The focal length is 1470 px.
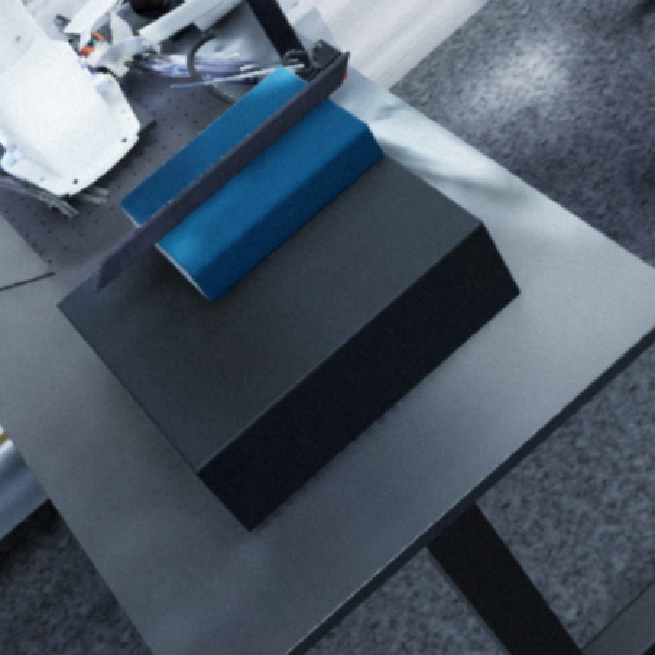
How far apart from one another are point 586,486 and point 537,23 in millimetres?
1079

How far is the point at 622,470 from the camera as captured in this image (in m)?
2.178

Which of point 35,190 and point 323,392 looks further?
point 35,190

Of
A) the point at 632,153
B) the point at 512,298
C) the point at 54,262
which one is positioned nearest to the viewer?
the point at 512,298

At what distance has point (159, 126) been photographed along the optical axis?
1.869 metres

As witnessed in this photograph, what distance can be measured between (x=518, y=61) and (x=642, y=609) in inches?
50.17

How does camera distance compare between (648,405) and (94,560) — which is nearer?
(94,560)

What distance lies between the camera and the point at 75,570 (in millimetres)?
2541

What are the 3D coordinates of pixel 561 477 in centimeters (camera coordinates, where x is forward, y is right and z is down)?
(221.7, 35.1, 22.5)

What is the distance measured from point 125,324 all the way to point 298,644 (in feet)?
1.263

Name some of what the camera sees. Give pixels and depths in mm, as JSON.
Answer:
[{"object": "blue case", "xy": [275, 185], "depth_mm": 1451}]

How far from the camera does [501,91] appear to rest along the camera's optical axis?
9.203ft

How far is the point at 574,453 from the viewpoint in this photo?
2.233 meters

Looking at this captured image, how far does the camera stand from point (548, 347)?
1391 mm

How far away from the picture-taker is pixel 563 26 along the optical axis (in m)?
2.840

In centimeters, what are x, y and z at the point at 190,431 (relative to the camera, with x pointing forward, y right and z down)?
(136.5, -12.7, 9.7)

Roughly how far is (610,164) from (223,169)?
49.16 inches

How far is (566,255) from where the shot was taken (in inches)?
57.14
